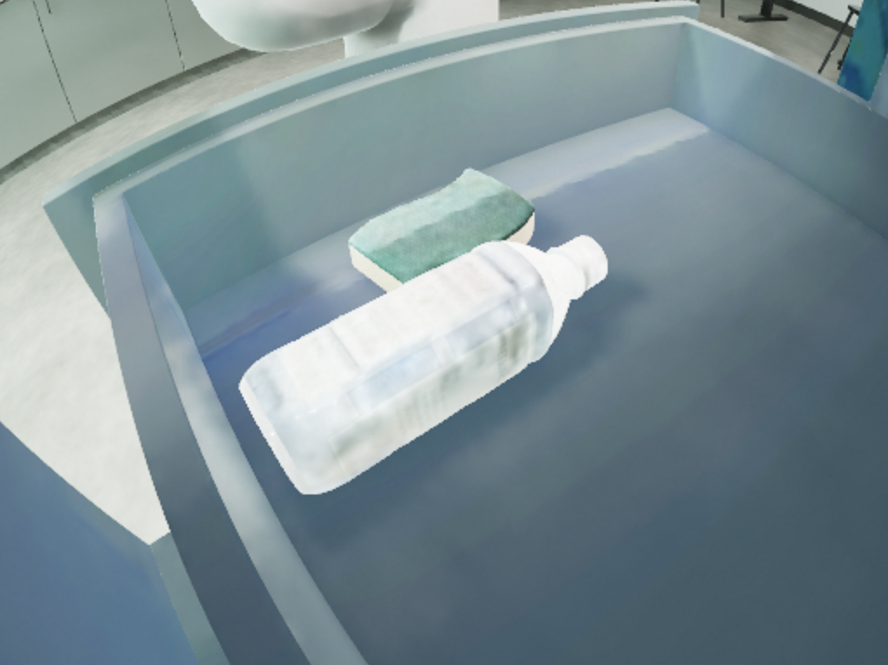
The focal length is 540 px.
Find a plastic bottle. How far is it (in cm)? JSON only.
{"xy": [408, 361], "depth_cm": 22.5}
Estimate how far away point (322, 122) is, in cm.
30.0
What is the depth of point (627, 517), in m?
0.24
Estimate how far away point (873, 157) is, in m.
0.37
